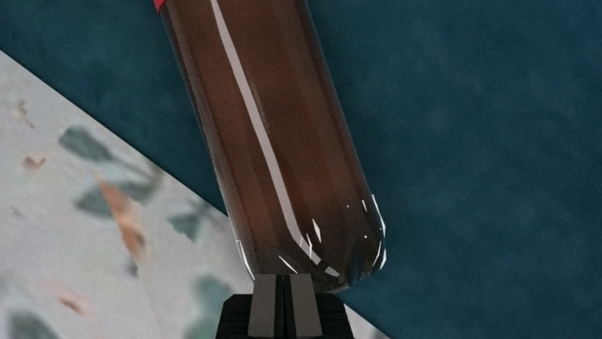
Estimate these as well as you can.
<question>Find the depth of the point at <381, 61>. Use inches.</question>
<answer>About 11.5 in</answer>
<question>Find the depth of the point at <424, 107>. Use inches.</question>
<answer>About 11.5 in</answer>
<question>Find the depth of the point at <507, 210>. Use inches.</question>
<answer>About 11.6 in</answer>
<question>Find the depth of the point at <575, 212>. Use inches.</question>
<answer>About 11.6 in</answer>
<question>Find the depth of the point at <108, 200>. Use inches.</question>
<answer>About 11.2 in</answer>
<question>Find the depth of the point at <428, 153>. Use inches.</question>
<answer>About 11.5 in</answer>
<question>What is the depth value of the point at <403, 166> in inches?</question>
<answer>About 11.5 in</answer>
